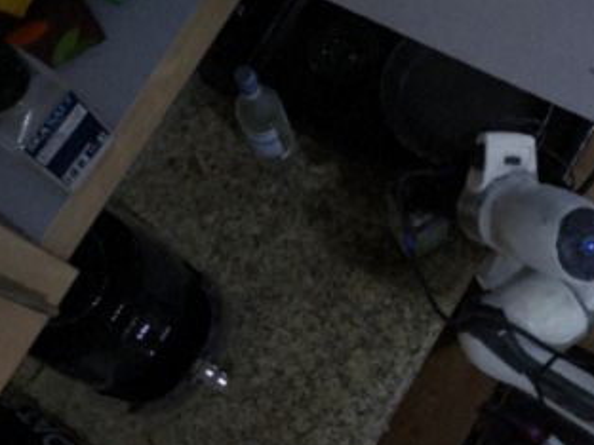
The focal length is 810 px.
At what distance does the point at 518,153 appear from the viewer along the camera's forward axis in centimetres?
91.2

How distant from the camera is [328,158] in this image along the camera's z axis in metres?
1.440

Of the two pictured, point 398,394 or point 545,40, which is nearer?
point 545,40

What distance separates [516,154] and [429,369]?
1.394 meters

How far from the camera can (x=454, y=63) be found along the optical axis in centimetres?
138.6

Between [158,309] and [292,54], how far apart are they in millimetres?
561

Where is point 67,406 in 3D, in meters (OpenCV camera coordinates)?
(-0.397, 0.318, 1.375)

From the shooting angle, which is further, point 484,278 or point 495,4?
point 484,278

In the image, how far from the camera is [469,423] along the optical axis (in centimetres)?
216.3

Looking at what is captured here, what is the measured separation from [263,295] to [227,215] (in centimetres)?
16.1

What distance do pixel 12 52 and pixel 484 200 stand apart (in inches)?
20.23

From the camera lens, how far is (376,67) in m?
1.427

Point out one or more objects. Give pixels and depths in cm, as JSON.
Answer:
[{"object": "air fryer basket", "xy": [210, 375], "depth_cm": 119.2}, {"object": "salt container", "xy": [77, 137], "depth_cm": 70.9}, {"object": "clear bottle", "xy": [275, 145], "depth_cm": 133.6}]

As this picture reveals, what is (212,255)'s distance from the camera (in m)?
1.417

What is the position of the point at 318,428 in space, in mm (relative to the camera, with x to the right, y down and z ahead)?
(35, 336, 1310)

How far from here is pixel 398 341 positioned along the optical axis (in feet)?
4.375

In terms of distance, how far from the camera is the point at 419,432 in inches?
85.52
